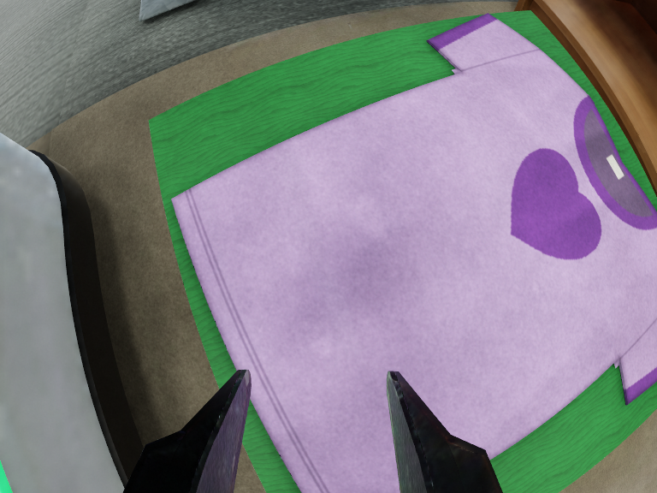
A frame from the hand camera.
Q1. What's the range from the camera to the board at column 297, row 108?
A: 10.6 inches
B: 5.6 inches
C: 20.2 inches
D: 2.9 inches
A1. A

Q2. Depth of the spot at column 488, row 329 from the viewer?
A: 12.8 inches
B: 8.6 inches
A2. B

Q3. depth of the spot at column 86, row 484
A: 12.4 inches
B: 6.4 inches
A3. B

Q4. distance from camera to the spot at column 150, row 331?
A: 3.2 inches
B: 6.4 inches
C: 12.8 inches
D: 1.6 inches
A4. C

